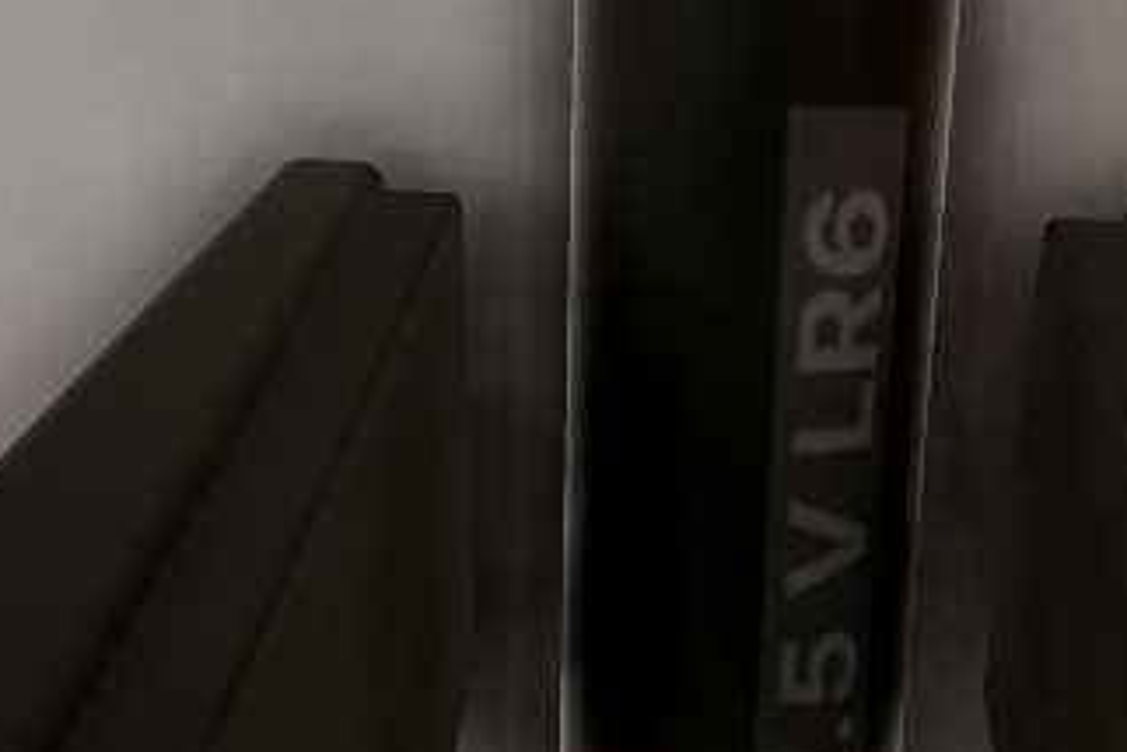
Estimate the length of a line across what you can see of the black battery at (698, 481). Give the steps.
Physical span ≈ 1.3 cm
Opposite edges: (567, 474), (920, 493)
Apparent span = √((920 − 567)² + (493 − 474)²) = 354 px
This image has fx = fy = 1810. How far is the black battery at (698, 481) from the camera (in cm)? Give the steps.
Distance = focal length × physical span / apparent span = 1810 × 1.3 / 354 = 6.6 cm
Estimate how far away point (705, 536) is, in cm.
6.6
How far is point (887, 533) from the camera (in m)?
0.068
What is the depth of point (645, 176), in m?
0.063
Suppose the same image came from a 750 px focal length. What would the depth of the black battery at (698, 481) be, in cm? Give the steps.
Distance = focal length × physical span / apparent span = 750 × 1.3 / 354 = 2.8 cm
